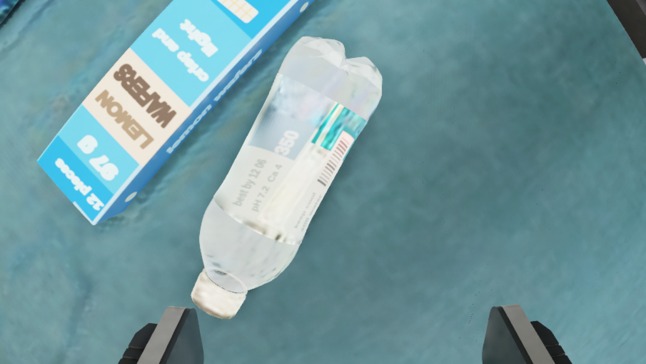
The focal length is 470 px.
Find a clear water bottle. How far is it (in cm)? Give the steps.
Location: (330, 113)
Edge pixels: (243, 144), (326, 190)
Size in pixels = √((326 - 243)² + (190 - 144)²) = 95 px
Actual size ≈ 5.2 cm
Depth = focal length × actual size / size in pixels = 470 × 5.2 / 95 = 25.7 cm
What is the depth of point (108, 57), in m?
0.288
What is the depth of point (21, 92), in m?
0.283
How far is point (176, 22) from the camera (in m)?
0.244
